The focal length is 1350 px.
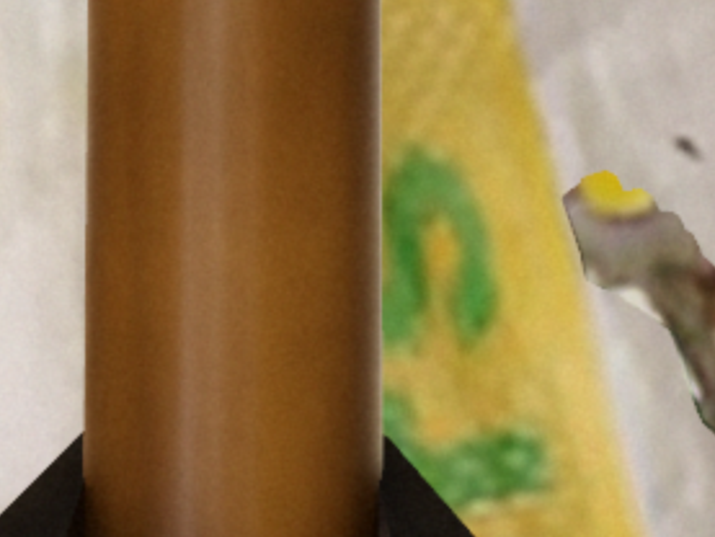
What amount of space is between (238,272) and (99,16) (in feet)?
0.09

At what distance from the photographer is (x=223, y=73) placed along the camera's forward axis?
0.11 metres

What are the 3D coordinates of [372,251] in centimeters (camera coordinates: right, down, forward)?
(0.1, -0.1, 11.5)

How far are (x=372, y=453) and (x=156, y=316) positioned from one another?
2.2 centimetres

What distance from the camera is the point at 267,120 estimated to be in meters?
0.11

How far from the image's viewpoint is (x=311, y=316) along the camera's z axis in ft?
0.35

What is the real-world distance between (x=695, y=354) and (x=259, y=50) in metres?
0.10

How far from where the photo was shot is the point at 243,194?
107 mm

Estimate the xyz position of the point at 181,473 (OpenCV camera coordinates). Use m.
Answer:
(-0.014, 0.016, 0.105)

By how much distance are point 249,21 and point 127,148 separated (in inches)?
0.56

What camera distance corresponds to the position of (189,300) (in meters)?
0.11

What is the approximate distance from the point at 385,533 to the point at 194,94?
38mm

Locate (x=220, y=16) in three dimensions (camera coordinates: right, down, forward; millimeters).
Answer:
(-11, -20, 108)

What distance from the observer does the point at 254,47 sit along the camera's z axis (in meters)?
0.11

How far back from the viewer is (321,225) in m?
0.11

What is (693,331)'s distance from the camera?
18.8cm

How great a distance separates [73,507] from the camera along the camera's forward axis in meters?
0.11

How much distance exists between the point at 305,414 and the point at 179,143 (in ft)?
0.08
